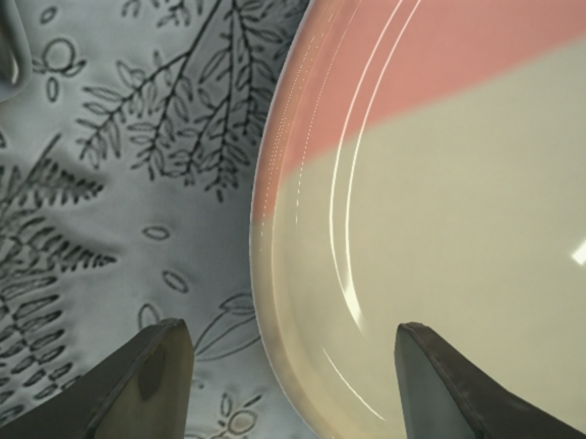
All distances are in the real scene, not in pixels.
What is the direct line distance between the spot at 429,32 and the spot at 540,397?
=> around 5.0 in
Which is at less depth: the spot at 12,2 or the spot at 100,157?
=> the spot at 12,2
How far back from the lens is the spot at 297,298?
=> around 6.9 in
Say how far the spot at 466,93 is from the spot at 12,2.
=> around 3.6 in
